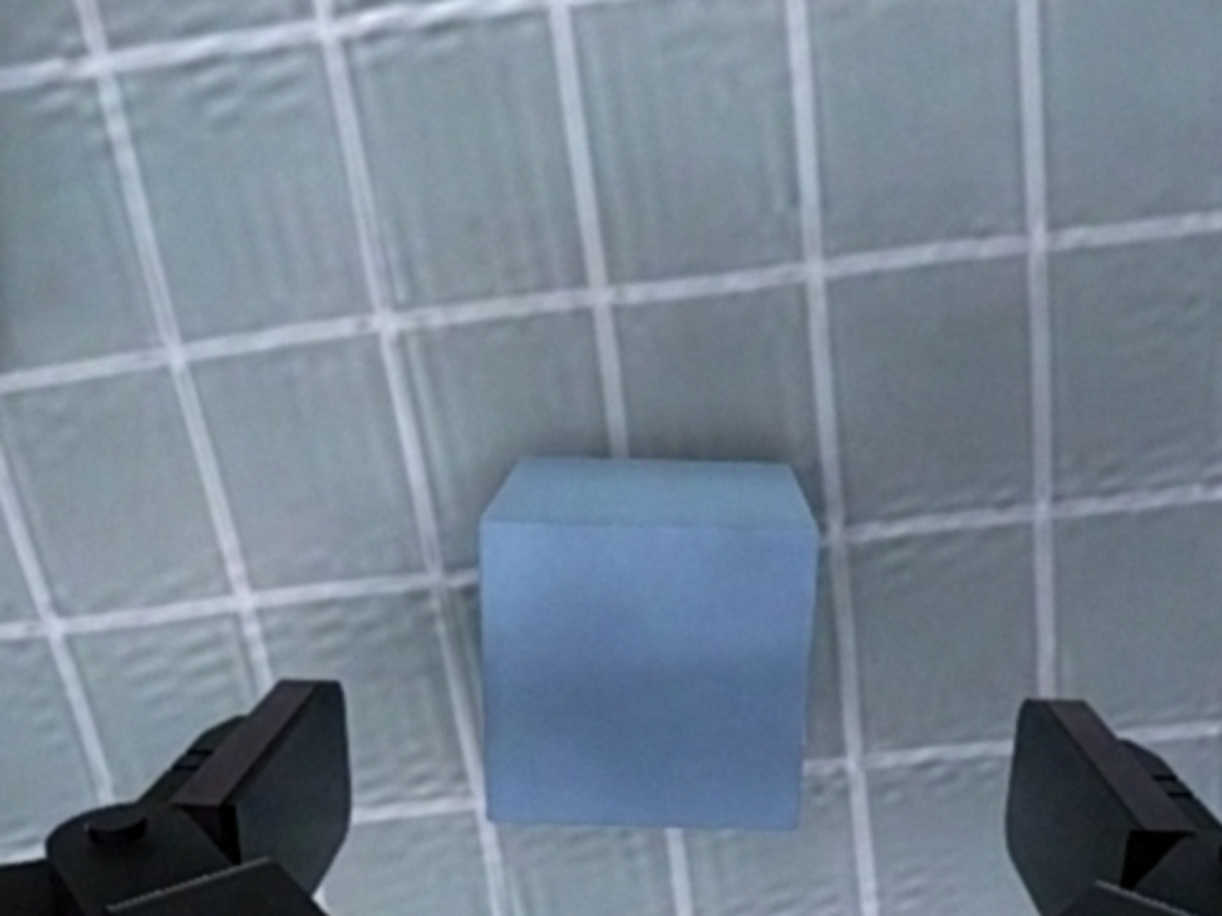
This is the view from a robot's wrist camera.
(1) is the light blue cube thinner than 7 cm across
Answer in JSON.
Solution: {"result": true}
